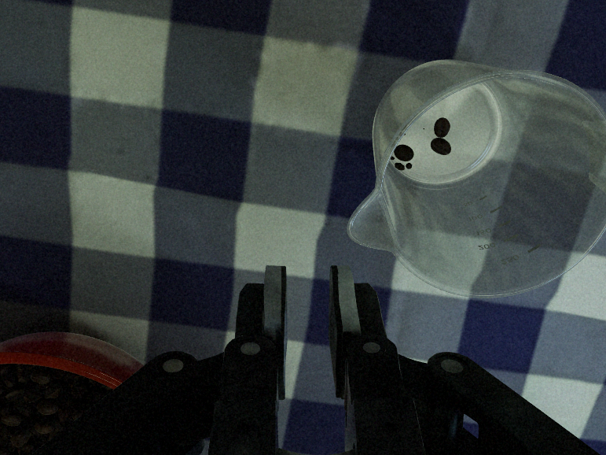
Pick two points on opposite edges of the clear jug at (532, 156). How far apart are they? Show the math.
True size: about 8.1 cm
Edge pixels: (520, 293), (541, 71)
Size in pixels = sqrt((541 - 520)^2 + (293 - 71)^2) = 223 px
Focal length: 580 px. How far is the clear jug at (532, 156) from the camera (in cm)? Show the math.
Depth = focal length * true size / size in pixels = 580 * 8.1 / 223 = 21.1 cm
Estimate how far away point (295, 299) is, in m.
0.315
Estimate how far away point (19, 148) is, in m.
0.287
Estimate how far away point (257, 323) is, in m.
0.158
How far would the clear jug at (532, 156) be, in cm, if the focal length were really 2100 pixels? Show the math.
Depth = focal length * true size / size in pixels = 2100 * 8.1 / 223 = 76.3 cm
